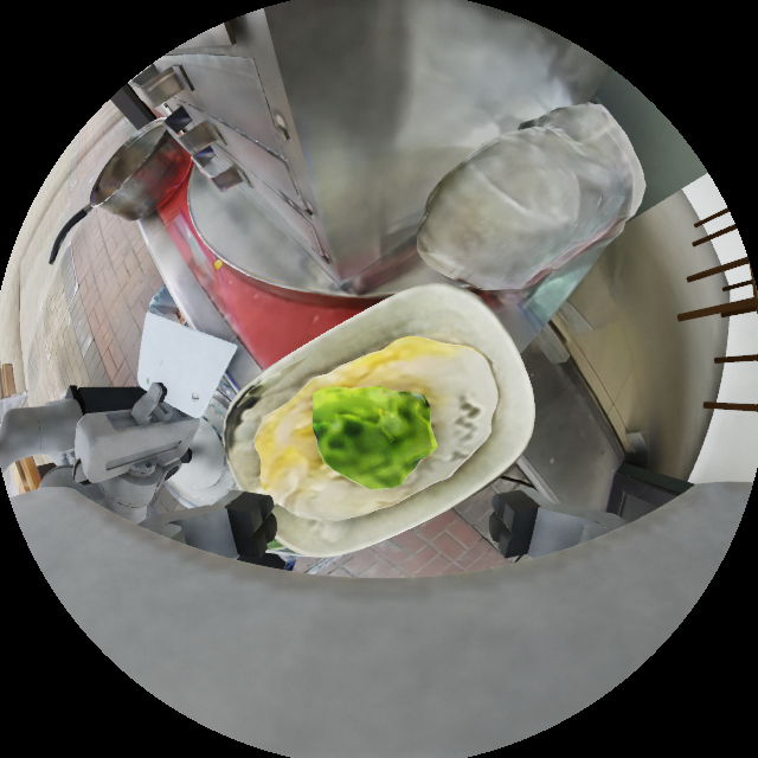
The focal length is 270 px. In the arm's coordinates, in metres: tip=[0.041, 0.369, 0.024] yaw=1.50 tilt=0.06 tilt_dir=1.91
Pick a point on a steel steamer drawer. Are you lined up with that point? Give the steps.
Steel steamer drawer: pixel (237, 178)
Where the gripper would land: (378, 474)
Error right in the image ≈ -0.118 m
Error up in the image ≈ 0.222 m
Image right, in the arm's axes = (cos(yaw), sin(yaw)) = (cos(1.50), sin(1.50)) = (0.071, 0.997)
Image up, in the arm's axes = (-sin(yaw), cos(yaw)) = (-0.997, 0.071)
Move = error right × image right + error up × image up = -0.118 × (0.071, 0.997) + 0.222 × (-0.997, 0.071) = (-0.230, -0.102) m
Target = tip + move = (0.041, 0.369) + (-0.230, -0.102) = (-0.189, 0.267) m
Distance to move = √((-0.230)² + (-0.102)²) = 0.252 m
Lined up (within 0.02 m)? 0.252 ≥ 0.02, so no
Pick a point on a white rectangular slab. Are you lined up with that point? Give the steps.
White rectangular slab: pixel (187, 371)
Where the gripper would land: (378, 474)
Error right in the image ≈ -0.199 m
Error up in the image ≈ 0.059 m
Image right, in the arm's axes = (cos(yaw), sin(yaw)) = (cos(1.50), sin(1.50)) = (0.071, 0.997)
Image up, in the arm's axes = (-sin(yaw), cos(yaw)) = (-0.997, 0.071)
Move = error right × image right + error up × image up = -0.199 × (0.071, 0.997) + 0.059 × (-0.997, 0.071) = (-0.073, -0.194) m
Target = tip + move = (0.041, 0.369) + (-0.073, -0.194) = (-0.032, 0.175) m
Distance to move = √((-0.073)² + (-0.194)²) = 0.207 m
Lined up (within 0.02 m)? 0.207 ≥ 0.02, so no
